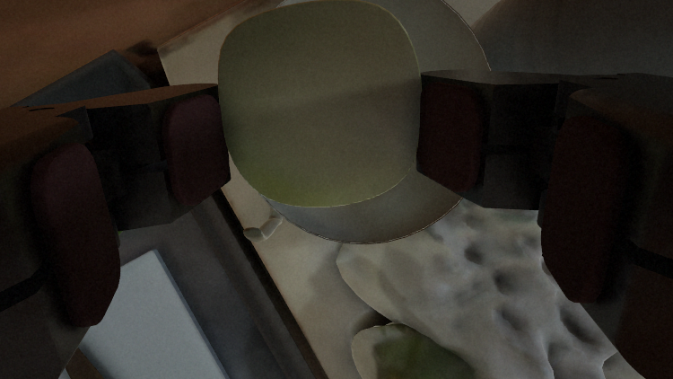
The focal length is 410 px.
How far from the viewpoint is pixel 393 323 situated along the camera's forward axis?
37.3 cm

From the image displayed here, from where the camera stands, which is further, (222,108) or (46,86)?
(46,86)

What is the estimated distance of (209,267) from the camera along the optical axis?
0.401m

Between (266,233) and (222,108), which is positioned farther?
(266,233)

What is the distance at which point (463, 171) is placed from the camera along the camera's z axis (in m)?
0.117

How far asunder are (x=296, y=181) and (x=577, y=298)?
92 millimetres

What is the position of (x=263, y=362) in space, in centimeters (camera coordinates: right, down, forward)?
(-7.5, 17.5, 41.1)

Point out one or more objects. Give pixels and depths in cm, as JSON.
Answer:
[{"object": "pale rounded vegetable", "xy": [353, 67], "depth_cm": 13.1}]

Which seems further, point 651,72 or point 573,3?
point 573,3

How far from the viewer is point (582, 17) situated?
0.164 meters

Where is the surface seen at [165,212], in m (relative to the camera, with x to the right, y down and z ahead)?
(-0.047, 0.006, 0.112)

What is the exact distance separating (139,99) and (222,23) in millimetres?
285

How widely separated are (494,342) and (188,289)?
0.919 feet

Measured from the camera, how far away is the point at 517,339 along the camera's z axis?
1.033ft

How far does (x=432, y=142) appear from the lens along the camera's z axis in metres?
0.131

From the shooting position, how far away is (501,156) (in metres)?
0.110

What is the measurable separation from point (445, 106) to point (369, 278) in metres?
0.261

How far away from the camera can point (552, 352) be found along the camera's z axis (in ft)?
1.099
